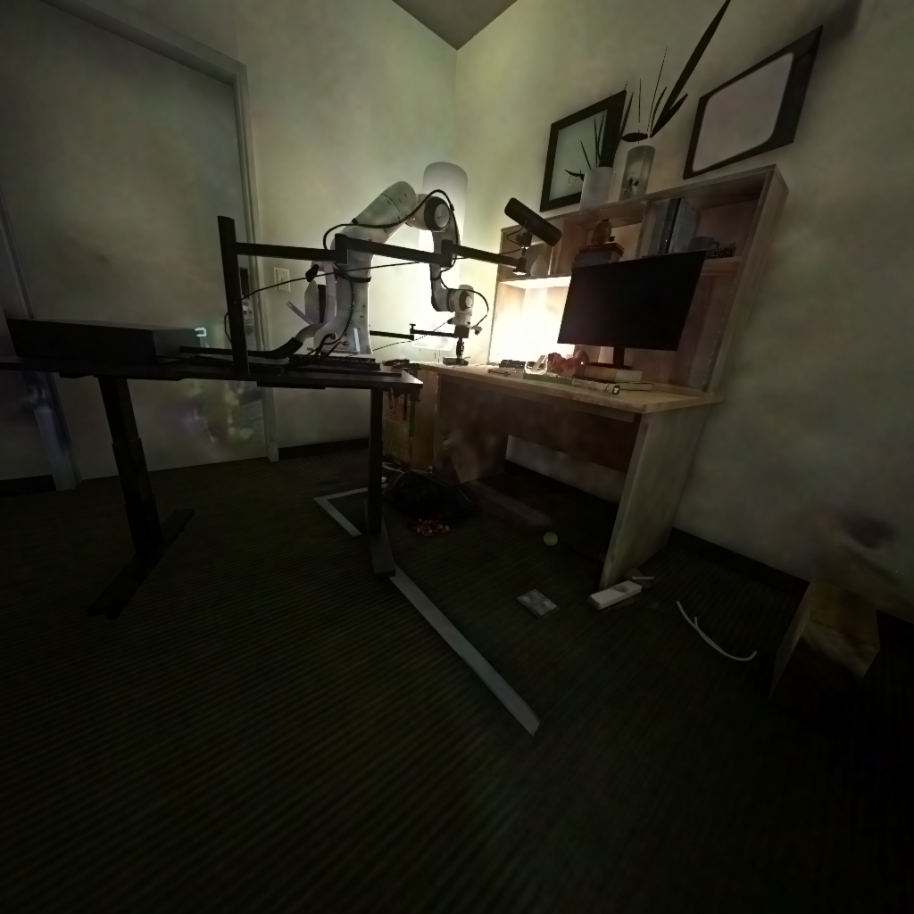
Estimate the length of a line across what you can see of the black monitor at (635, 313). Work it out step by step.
Real span: about 52.9 cm
Edge pixels: (560, 324), (690, 306)
Span in pixels = sqrt((690 - 560)^2 + (324 - 306)^2) = 131 px
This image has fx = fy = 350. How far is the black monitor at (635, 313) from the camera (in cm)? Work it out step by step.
Distance from the camera = focal length * real span / span in pixels = 350 * 52.9 / 131 = 141.3 cm
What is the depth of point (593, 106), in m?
1.764
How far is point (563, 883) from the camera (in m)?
0.618
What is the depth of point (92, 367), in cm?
82.5
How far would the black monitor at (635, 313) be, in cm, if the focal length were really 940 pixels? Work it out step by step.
Distance from the camera = focal length * real span / span in pixels = 940 * 52.9 / 131 = 379.6 cm
